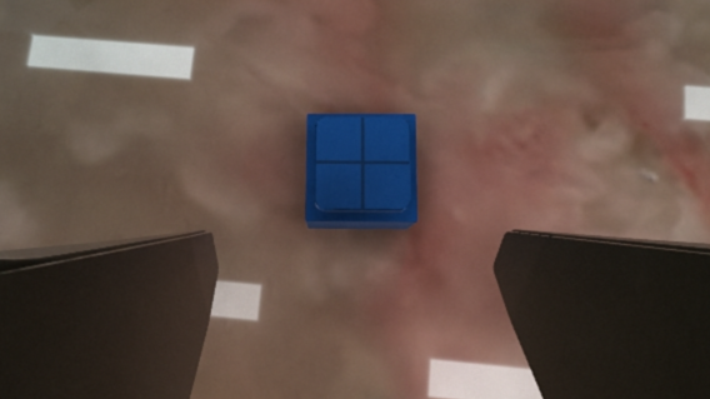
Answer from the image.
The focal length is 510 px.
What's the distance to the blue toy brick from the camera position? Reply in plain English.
Close to 141 millimeters.
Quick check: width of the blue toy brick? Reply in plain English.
It's about 32 millimeters across.
